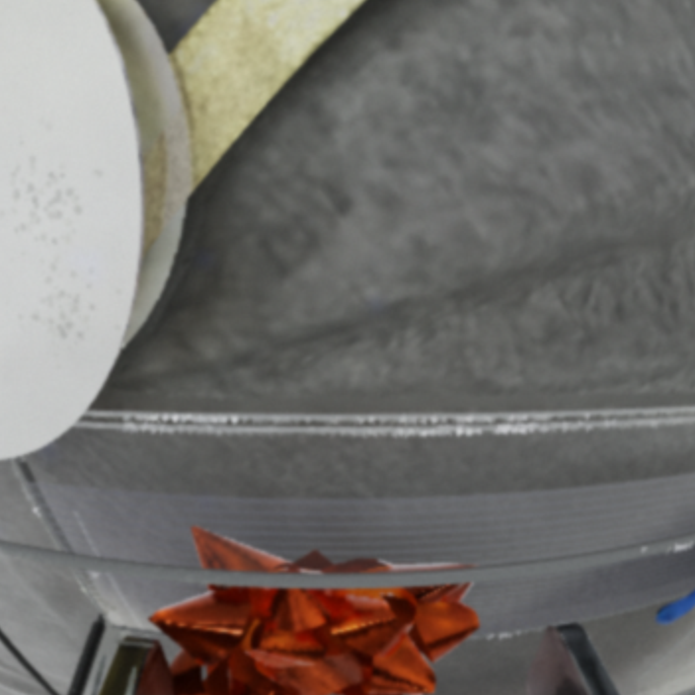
claw tip to point (474, 316) distance:
6.8 cm
Vertical direction from the gripper axis to point (202, 389) in wrist view:
up
point (202, 389) axial distance ahead of gripper:
1.2 cm
gripper translation to point (198, 277):
2.6 cm left, 7.2 cm up and 0.7 cm forward
point (202, 389) left-right relation to gripper:
left
